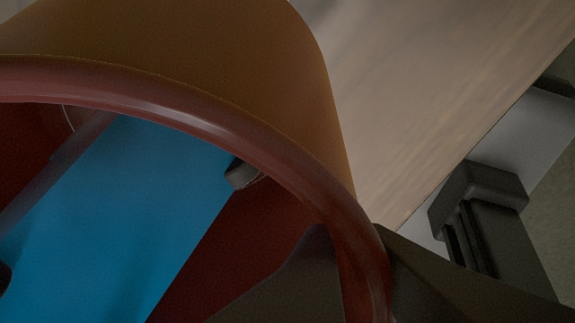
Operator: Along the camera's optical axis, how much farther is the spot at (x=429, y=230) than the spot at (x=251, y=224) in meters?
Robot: 1.006
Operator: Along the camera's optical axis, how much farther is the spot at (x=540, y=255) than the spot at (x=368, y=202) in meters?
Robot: 1.239
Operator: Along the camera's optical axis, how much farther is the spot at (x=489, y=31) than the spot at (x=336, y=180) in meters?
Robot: 0.124
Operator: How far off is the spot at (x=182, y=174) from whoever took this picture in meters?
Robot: 0.114
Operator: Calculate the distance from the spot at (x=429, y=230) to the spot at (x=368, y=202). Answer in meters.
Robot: 0.966
